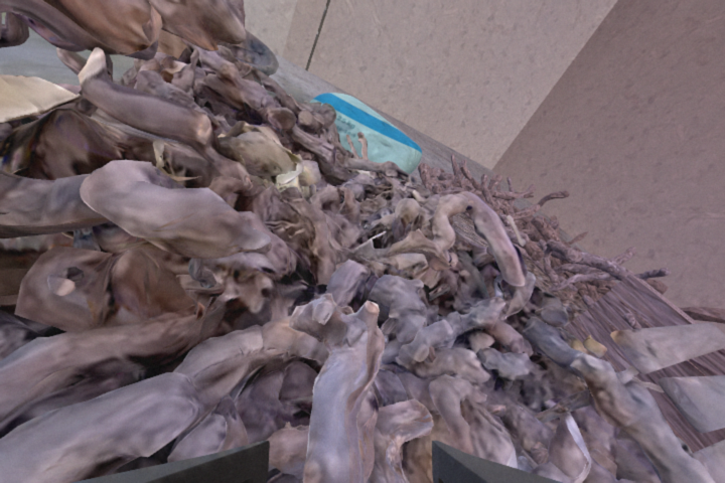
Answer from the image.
the root at <174, 205> L/R of the jaws: left
the root at <174, 205> distance along gripper axis: 1.1 inches
measured depth of pixel <115, 350>: 8.8 inches
the arched root at <510, 267> distance from lens: 18.4 inches
tool tip to pixel <402, 283> along axis: 9.5 inches
measured fingertip distance to pixel <86, 391>: 8.9 inches
lateral gap from the jaws to the arched root at <510, 267>: right by 8.8 inches
end effector lateral offset to pixel <402, 283>: right by 1.4 inches
